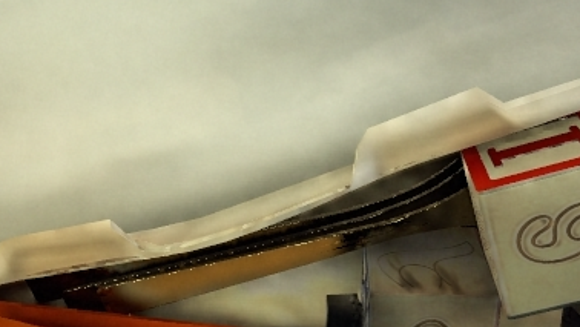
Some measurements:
Distance, the utensil at (269, 263) to pixel (370, 315) in cm? No need to be exact.
Answer: 3 cm.
Does pixel (370, 315) or pixel (82, 198) sit farther from the camera?
Answer: Pixel (82, 198).
Quick one: pixel (260, 221) or pixel (324, 171), which is farther out from the camera?
Answer: Pixel (324, 171).
Estimate the true distance between pixel (448, 223) and pixel (82, 198). Measure in cm. No need to be exact.
Answer: 10 cm.
How far is pixel (361, 34) from pixel (324, 171) in cm? No need to be exact.
Answer: 4 cm.
From this vantage point, how far off is the utensil at (269, 263) in cm? No need to be exact.
Answer: 18 cm.
